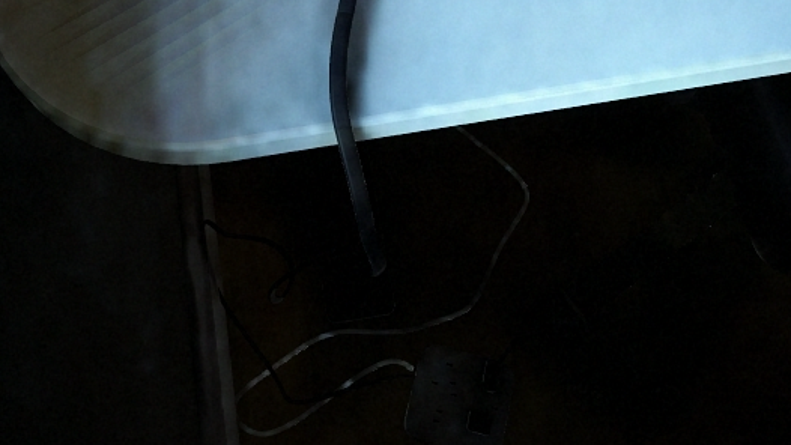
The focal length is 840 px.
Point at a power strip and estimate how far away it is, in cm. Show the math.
Pixel: (451, 403)
Edges: (412, 390), (507, 414)
Apparent size = √((507 - 412)² + (414 - 390)²) = 98 px
Real size ≈ 10.5 cm
Distance = focal length · real size / apparent size = 840 · 10.5 / 98 = 90.0 cm
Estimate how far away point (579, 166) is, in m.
1.047
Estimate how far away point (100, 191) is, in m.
0.606
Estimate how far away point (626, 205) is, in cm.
102.6
